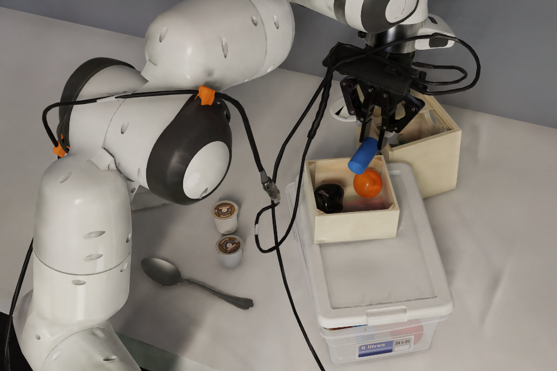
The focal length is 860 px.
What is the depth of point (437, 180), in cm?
158.0
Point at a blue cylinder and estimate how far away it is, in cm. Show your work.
Location: (364, 153)
Edge pixels: (352, 172), (375, 138)
Apparent size = sqrt((375 - 352)**2 + (172 - 138)**2) = 41 px
Actual size ~ 6.4 cm
Distance = focal length * actual size / apparent size = 860 * 6.4 / 41 = 134.2 cm
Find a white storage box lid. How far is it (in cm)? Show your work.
Location: (357, 276)
Edge pixels: (305, 254), (433, 234)
Apparent size = sqrt((433 - 305)**2 + (254 - 234)**2) = 130 px
Actual size ~ 20.5 cm
Distance = focal length * actual size / apparent size = 860 * 20.5 / 130 = 135.6 cm
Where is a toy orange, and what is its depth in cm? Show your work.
Location: (365, 188)
Edge pixels: (355, 191), (381, 176)
Apparent size = sqrt((381 - 355)**2 + (191 - 176)**2) = 30 px
Actual size ~ 4.9 cm
Distance = focal length * actual size / apparent size = 860 * 4.9 / 30 = 140.5 cm
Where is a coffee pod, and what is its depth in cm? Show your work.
Location: (224, 249)
Edge pixels: (225, 236), (237, 265)
Apparent size = sqrt((237 - 225)**2 + (265 - 236)**2) = 31 px
Actual size ~ 5.7 cm
Distance = focal length * actual size / apparent size = 860 * 5.7 / 31 = 158.1 cm
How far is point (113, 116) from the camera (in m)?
0.913
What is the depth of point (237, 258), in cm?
151.2
